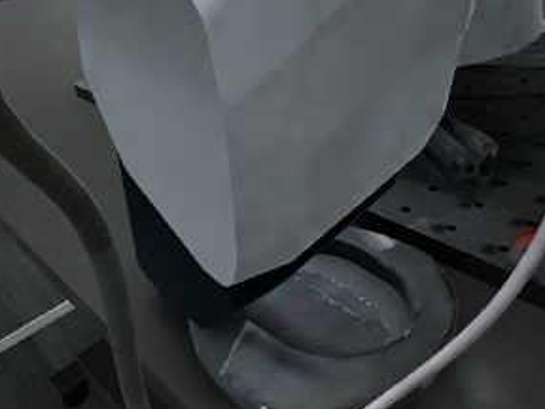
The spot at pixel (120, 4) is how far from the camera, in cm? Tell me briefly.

Depth: 14.6 cm.

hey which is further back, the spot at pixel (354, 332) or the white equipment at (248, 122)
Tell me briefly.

The spot at pixel (354, 332), by depth.

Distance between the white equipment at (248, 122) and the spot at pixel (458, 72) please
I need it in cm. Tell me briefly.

Roughly 33.6 cm in a straight line.

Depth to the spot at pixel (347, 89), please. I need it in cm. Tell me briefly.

Somewhere near 14.5 cm.

